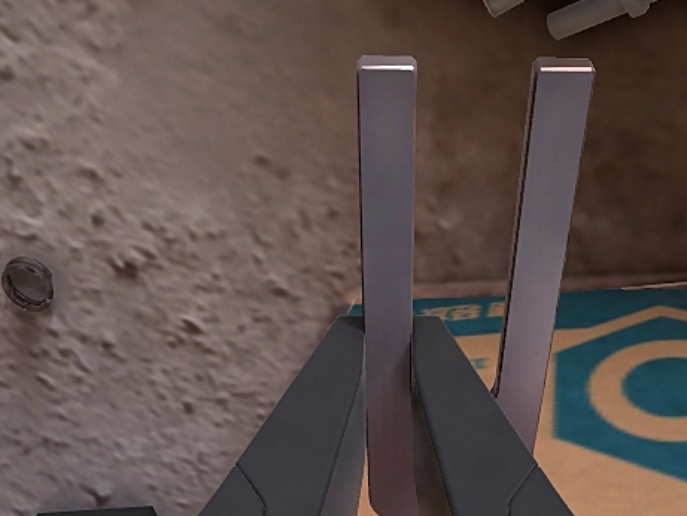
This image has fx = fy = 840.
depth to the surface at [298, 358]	32.8 cm
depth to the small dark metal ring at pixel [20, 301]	33.8 cm
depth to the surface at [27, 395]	37.1 cm
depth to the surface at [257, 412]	34.7 cm
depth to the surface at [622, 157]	25.9 cm
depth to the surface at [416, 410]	10.8 cm
